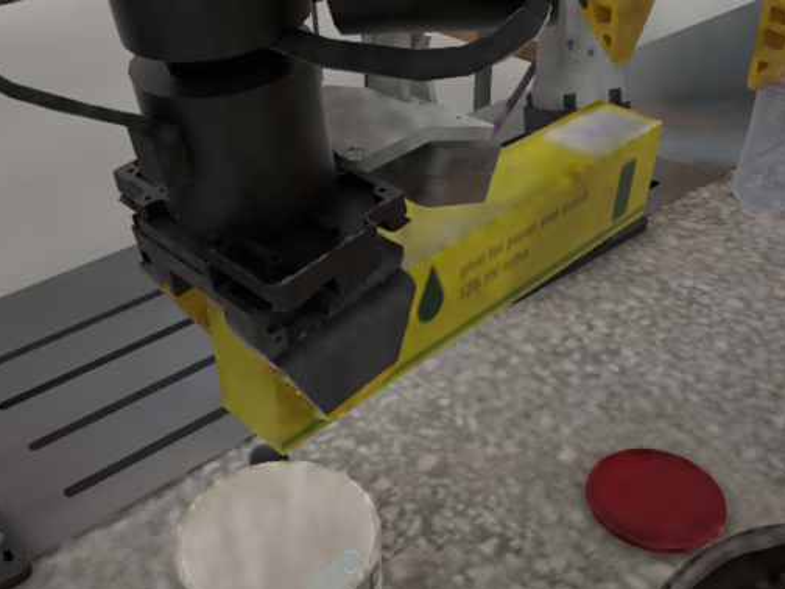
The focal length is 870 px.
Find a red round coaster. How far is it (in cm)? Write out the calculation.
Location: (630, 491)
Edge pixels: (586, 500), (725, 500)
Size in pixels = 725 - 586 = 139 px
Real size ~ 8.8 cm
Distance = focal length * real size / size in pixels = 870 * 8.8 / 139 = 55.1 cm
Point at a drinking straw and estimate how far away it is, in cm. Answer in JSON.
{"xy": [344, 563], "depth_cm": 33.2}
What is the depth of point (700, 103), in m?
1.081
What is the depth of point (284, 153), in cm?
25.8
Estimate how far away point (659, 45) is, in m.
1.256
